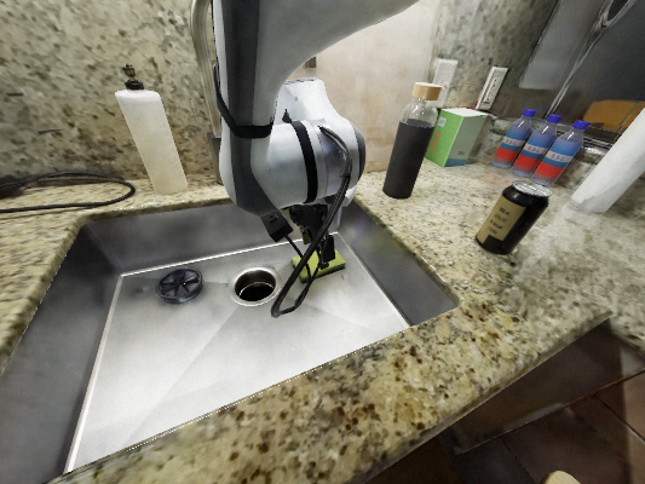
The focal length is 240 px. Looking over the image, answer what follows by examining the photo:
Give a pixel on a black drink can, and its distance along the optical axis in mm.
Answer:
(490,237), 398 mm

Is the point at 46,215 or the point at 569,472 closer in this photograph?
the point at 46,215

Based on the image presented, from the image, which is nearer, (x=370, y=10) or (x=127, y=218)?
(x=370, y=10)

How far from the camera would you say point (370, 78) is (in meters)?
0.535

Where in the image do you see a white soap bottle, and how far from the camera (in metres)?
(167, 162), 0.460 metres

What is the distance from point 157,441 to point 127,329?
310 mm

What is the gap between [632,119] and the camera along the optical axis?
0.916 metres

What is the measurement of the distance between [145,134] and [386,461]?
1.845ft

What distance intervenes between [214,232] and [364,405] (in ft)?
1.525

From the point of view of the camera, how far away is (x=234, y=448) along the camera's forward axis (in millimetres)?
197

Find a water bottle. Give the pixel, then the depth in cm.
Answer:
(558, 160), 64.0 cm

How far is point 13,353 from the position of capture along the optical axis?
10.37 inches

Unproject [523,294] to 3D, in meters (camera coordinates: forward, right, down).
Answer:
(0.346, 0.308, 0.080)

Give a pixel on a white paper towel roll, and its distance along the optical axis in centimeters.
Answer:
(604, 184), 53.4 centimeters

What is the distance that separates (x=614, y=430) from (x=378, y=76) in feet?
2.624

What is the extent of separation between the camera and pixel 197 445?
19.8 centimetres

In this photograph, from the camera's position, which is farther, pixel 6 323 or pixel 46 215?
pixel 46 215

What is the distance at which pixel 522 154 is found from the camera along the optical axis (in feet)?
2.347

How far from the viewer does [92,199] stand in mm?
465

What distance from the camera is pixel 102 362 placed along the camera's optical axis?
0.385 meters

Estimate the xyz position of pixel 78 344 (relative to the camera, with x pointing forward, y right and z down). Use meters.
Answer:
(0.355, -0.350, 0.148)
